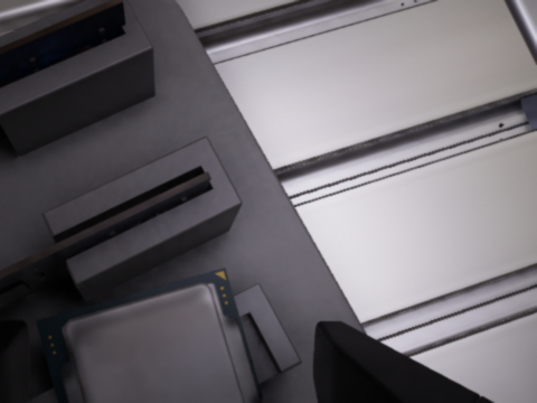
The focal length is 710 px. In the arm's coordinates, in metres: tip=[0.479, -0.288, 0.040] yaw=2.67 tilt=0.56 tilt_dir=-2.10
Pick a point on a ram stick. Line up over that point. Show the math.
Ram stick: at (21, 286)
Where the gripper would land: (169, 356)
Offset right in the picture ≈ -0.026 m
Offset up in the picture ≈ 0.012 m
Picture right, in the arm's axes = (cos(yaw), sin(yaw)) = (cos(2.67), sin(2.67)) = (-0.891, 0.454)
Picture up, in the arm's axes = (-sin(yaw), cos(yaw)) = (-0.454, -0.891)
Move = offset right × picture right + offset up × picture up = -0.026 × (-0.891, 0.454) + 0.012 × (-0.454, -0.891) = (0.018, -0.022) m
New position = tip + move = (0.479, -0.288) + (0.018, -0.022) = (0.497, -0.310) m
Length of the move = √(0.018² + (-0.022)²) = 0.028 m
Lined up already (within 0.02 m)? 0.028 ≥ 0.02, so no
